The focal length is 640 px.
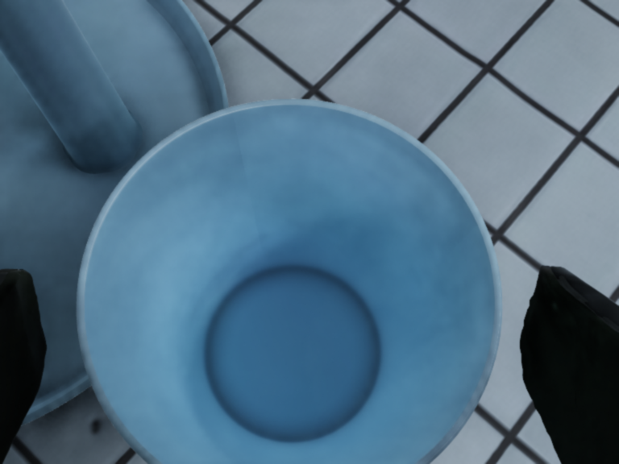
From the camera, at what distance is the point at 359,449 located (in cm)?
14.3

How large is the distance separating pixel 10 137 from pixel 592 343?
0.605 feet

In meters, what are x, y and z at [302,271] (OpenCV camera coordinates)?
(-0.002, 0.012, 0.196)

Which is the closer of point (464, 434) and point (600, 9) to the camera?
point (464, 434)

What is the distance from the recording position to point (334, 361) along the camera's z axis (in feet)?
0.61

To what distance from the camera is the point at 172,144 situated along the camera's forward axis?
0.12 m

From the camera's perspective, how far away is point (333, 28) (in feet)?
0.75

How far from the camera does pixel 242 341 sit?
0.619ft

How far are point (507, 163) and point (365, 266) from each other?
0.07m

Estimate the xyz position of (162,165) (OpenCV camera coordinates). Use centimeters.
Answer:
(-2.9, -1.3, 12.5)

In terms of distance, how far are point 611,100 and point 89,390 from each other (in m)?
0.20

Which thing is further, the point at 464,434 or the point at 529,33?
the point at 529,33

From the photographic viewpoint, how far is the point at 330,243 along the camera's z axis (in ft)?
0.59

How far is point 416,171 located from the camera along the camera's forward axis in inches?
5.06

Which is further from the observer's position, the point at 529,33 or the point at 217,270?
the point at 529,33

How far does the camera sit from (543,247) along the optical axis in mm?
204

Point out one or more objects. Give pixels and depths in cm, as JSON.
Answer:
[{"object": "blue cup", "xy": [334, 286], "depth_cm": 19.5}]

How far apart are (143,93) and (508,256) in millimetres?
131
